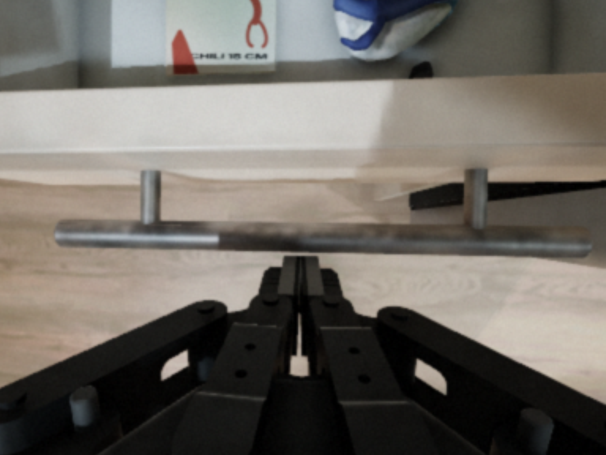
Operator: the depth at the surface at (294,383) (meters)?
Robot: It's about 0.082 m away.
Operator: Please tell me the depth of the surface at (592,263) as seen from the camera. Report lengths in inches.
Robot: The depth is 12.7 in.
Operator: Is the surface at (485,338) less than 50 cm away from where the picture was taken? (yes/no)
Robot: no
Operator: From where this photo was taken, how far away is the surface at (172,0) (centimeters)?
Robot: It's 19.0 cm away.
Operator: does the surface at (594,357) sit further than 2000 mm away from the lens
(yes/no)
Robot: no
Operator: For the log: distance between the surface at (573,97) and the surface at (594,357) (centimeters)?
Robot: Around 104.9 cm.
